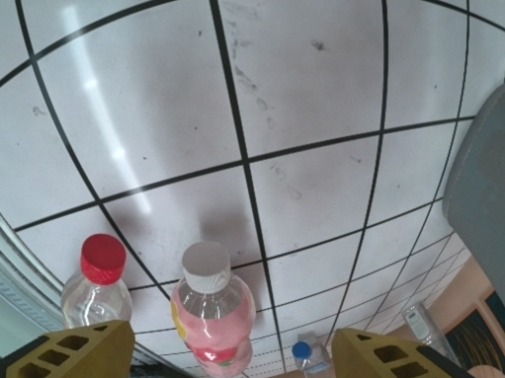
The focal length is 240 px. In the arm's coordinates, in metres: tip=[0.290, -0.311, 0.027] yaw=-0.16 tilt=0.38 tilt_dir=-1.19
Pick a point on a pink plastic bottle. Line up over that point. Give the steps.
Pink plastic bottle: at (227, 321)
Going straight down, the gripper lands at: (209, 202)
Error right in the image ≈ 0.000 m
Error up in the image ≈ -0.058 m
Image right, in the arm's axes = (cos(yaw), sin(yaw)) = (cos(-0.16), sin(-0.16)) = (0.987, -0.159)
Image up, in the arm's axes = (-sin(yaw), cos(yaw)) = (0.159, 0.987)
Move = error right · image right + error up · image up = 0.000 · (0.987, -0.159) + (-0.058) · (0.159, 0.987) = (-0.009, -0.057) m
Goal = tip + move = (0.290, -0.311) + (-0.009, -0.057) = (0.281, -0.368) m
Length of the move = √((-0.009)² + (-0.057)²) = 0.058 m
Lined up already (within 0.02 m)? 0.058 ≥ 0.02, so no
